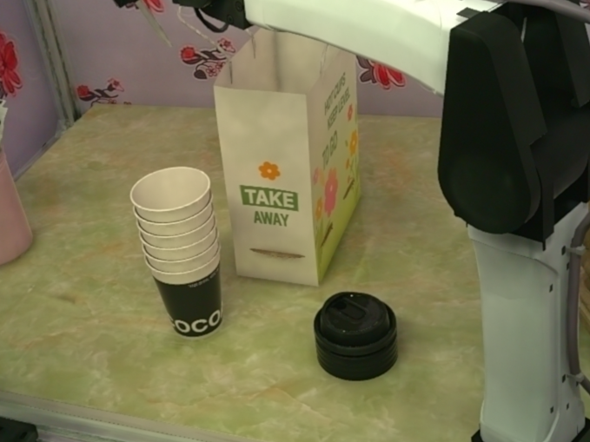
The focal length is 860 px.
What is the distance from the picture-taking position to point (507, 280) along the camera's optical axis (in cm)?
55.4

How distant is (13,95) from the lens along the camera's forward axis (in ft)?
4.788

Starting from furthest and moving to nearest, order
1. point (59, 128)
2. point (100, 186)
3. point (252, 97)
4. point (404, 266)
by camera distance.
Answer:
1. point (59, 128)
2. point (100, 186)
3. point (404, 266)
4. point (252, 97)

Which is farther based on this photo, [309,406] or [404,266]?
[404,266]

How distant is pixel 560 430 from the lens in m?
0.610

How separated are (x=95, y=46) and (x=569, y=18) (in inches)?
45.40

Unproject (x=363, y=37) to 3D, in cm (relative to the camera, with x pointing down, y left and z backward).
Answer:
(-11.6, -4.3, -54.4)

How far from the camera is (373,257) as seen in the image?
1.105 m

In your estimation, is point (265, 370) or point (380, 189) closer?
point (265, 370)

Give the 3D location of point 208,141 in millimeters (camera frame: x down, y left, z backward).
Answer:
(-131, 144, -1410)

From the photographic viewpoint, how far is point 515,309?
0.563 m

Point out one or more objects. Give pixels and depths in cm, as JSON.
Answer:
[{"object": "stacked paper cup", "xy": [181, 194], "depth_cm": 97.0}, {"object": "white paper takeout bag", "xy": [292, 140], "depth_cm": 95.5}]

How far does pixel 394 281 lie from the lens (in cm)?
106.0

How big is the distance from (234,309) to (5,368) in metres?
0.281

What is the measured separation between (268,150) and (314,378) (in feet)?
0.853

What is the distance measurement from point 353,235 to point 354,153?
0.371 feet

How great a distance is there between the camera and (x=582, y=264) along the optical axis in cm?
100.5

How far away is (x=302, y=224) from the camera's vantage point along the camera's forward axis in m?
1.017
